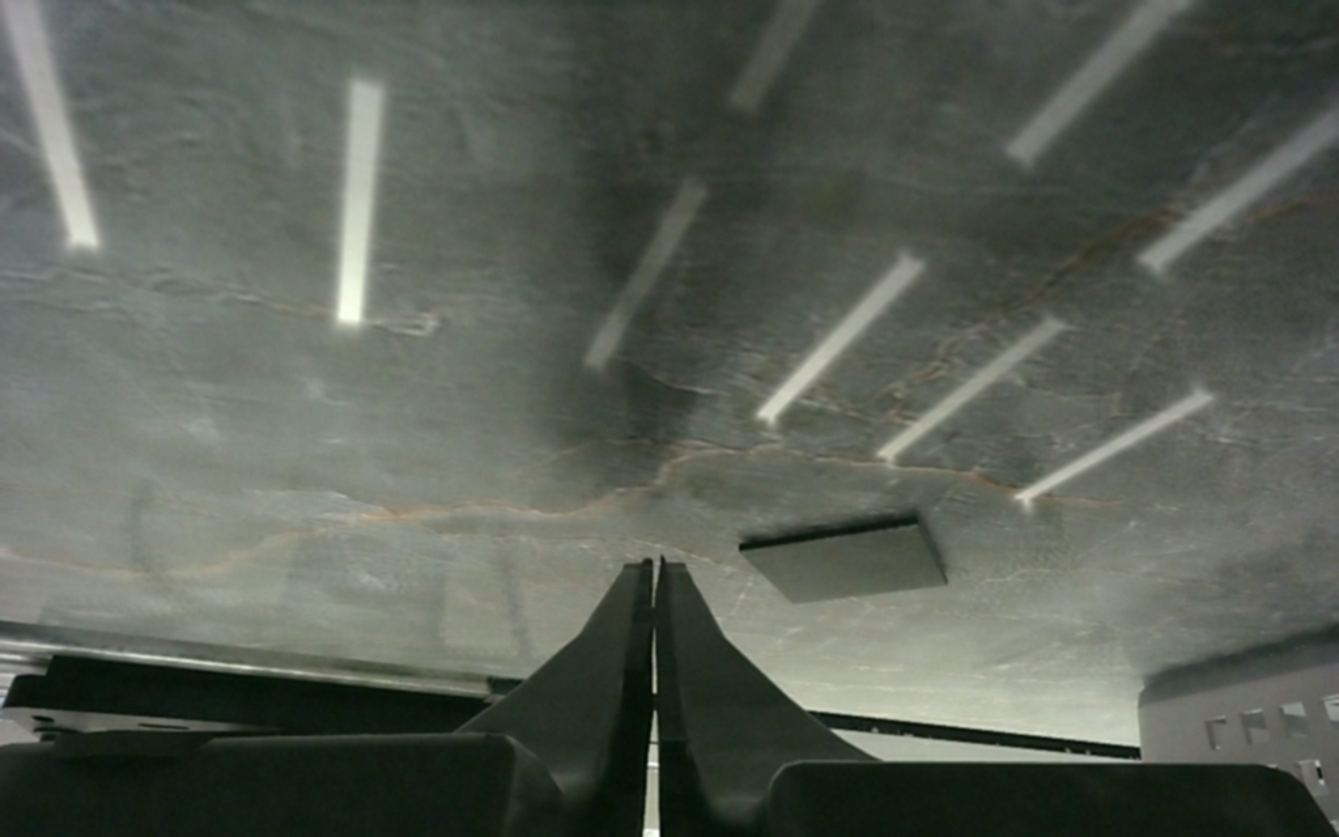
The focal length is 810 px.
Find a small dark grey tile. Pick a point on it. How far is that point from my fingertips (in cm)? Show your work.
Where the fingertips would meet: at (653, 554), depth: about 14.0 cm
Small dark grey tile: at (891, 552), depth: about 16.6 cm
Forward = object depth - fingertip depth = 16.6 - 14.0 = 2.6 cm
Right of the fingertips: about 4.8 cm
Down from the fingertips: about 0.4 cm
Total distance = sqrt(forward^2 + right^2 + down^2) = sqrt(2.6^2 + 4.8^2 + 0.4^2) = 5.5 cm
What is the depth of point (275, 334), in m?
0.109
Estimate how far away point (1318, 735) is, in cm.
20.4
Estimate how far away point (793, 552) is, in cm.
16.6
